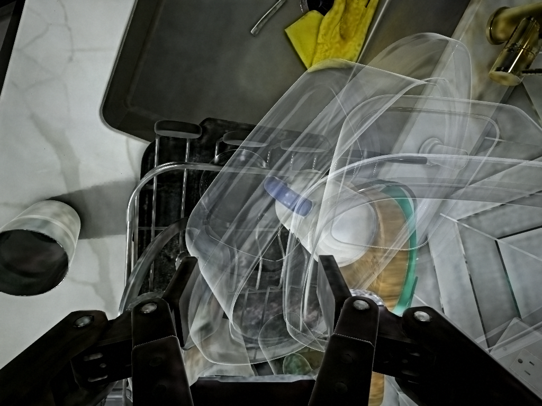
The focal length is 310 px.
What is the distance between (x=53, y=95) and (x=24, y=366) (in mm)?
329

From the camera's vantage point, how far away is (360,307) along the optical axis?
10.3 cm

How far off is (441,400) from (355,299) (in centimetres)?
3.7

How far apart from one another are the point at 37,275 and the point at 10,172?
0.115 m

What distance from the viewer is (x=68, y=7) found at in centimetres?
30.3

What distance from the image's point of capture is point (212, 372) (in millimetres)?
340

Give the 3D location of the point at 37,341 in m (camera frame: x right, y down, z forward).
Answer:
(-0.066, 0.039, 0.088)

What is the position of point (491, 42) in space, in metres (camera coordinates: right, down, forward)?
(0.335, -0.245, 0.475)

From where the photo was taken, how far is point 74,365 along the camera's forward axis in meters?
0.095

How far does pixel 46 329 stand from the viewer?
1.330ft

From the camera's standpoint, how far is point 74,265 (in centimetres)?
38.9

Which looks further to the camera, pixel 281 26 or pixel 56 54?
pixel 281 26

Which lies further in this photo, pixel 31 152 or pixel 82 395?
pixel 31 152

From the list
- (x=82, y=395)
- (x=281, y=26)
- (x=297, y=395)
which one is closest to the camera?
(x=297, y=395)

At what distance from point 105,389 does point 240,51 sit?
59.7 centimetres

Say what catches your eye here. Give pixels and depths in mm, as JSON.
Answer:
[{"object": "brass faucet", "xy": [511, 21], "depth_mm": 439}, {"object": "faucet handle", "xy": [522, 60], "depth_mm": 416}, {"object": "rack", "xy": [181, 127], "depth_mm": 241}, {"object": "spoon", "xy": [273, 9], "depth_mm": 580}, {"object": "silver cup", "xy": [50, 231], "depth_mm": 284}]

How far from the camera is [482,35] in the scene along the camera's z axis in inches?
18.55

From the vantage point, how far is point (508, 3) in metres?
0.467
